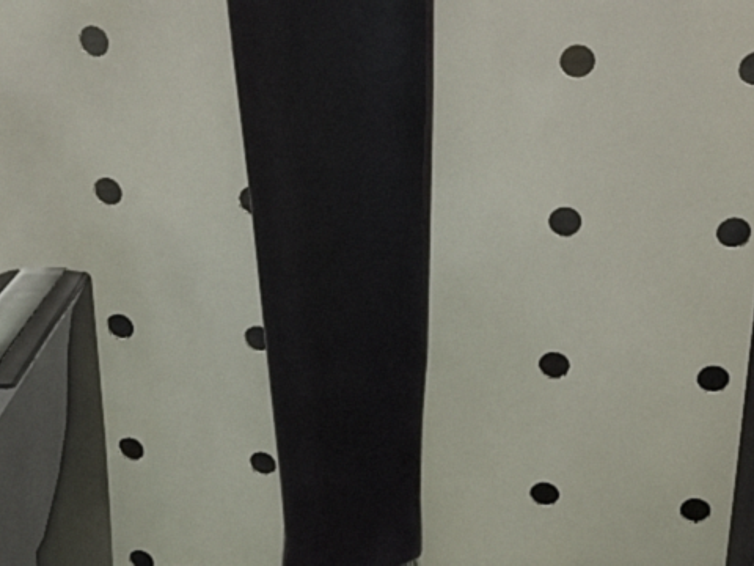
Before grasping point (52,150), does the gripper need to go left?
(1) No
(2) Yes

2

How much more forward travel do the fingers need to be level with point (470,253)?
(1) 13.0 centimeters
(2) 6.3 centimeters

1

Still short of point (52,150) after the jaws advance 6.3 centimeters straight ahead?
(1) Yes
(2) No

1

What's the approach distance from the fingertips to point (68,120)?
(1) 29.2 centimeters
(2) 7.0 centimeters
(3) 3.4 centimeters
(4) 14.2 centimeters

4

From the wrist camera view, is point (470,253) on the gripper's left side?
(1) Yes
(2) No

2

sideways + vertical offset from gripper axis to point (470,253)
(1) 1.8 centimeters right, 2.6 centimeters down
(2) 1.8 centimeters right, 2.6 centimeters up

1

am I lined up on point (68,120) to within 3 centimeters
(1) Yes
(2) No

2

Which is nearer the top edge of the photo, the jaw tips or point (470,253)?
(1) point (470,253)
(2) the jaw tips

1

